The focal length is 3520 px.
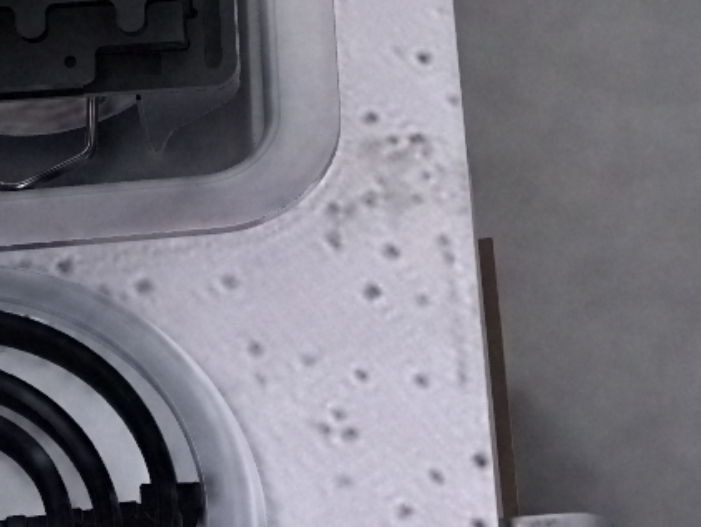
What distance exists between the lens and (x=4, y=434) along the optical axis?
2.275ft

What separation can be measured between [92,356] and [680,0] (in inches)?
33.46

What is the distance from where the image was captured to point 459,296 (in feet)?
2.377

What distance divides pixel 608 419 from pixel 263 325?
0.699 metres

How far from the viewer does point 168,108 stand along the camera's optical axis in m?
0.739

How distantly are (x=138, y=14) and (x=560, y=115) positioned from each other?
2.640ft

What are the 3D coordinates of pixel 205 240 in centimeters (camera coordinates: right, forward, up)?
(-3.0, 73.7, 0.5)

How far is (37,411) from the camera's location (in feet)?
2.288

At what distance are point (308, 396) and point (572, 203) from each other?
76.2 centimetres

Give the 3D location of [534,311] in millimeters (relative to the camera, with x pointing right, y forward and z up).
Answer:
(75, 1441, -20)

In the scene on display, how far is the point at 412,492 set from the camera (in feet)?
2.300

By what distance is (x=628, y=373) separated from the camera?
142.2 centimetres

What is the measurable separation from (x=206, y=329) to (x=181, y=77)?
5.3cm

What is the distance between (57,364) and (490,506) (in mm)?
92

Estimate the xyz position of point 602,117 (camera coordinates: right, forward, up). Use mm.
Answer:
(106, 1490, 62)

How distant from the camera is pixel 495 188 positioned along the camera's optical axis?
58.06 inches

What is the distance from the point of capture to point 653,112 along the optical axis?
4.886 ft

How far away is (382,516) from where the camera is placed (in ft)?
2.292
